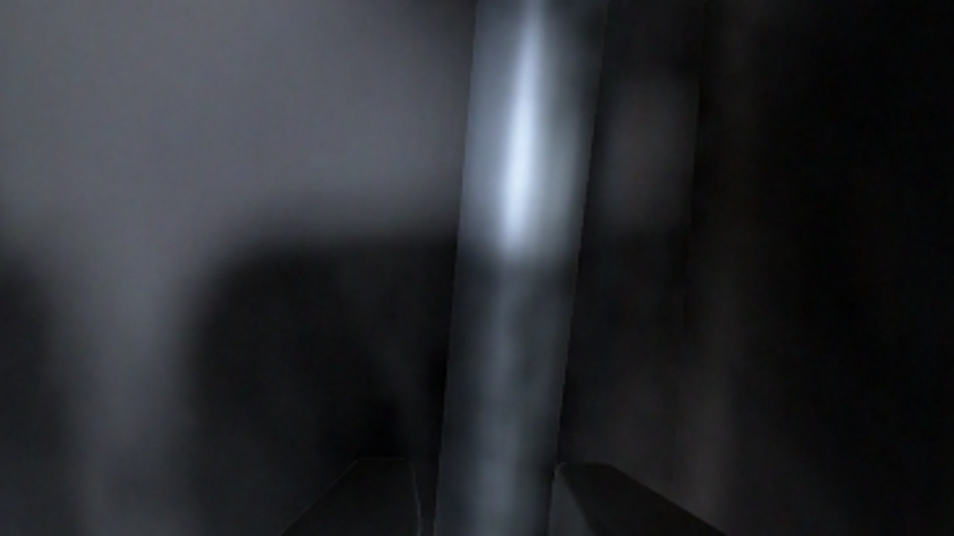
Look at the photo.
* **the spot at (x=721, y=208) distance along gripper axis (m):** 0.006
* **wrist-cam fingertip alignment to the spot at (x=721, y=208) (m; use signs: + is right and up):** (0.018, 0.024)
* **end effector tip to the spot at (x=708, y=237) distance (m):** 0.028
